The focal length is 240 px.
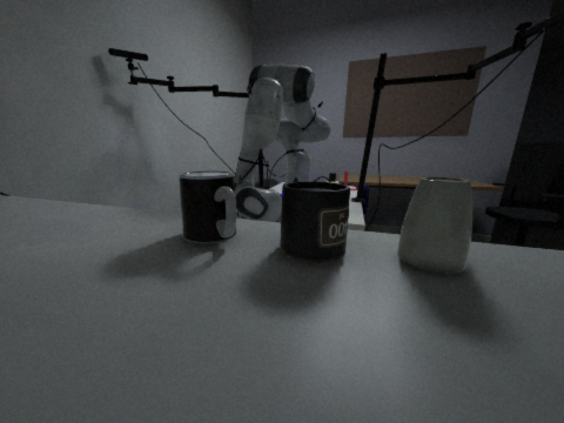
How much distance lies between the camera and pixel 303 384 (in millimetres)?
149

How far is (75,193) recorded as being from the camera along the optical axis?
3.219 feet

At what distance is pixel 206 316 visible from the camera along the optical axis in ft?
0.65

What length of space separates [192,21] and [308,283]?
2207 millimetres

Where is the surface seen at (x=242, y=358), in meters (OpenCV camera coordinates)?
(-0.029, 0.101, 0.162)

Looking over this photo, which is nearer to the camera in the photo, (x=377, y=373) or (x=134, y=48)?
(x=377, y=373)

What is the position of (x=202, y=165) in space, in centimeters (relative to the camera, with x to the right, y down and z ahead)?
(-71.8, -40.5, 200.7)

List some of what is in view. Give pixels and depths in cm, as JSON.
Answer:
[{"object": "black mug", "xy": [301, 213], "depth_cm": 29.5}, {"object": "white mug", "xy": [448, 201], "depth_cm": 28.5}]

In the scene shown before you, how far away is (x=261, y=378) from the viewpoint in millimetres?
149

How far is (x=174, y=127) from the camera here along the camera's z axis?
5.281ft

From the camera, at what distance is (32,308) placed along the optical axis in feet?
0.62

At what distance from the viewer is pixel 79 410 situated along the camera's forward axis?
119 millimetres

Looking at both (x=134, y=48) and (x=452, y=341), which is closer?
(x=452, y=341)

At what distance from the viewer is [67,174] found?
3.088 ft

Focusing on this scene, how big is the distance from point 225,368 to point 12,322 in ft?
0.62

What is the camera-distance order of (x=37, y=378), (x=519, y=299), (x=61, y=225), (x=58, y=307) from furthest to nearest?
(x=61, y=225) → (x=519, y=299) → (x=58, y=307) → (x=37, y=378)

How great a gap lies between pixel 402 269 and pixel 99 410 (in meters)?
0.30

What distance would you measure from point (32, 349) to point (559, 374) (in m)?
0.35
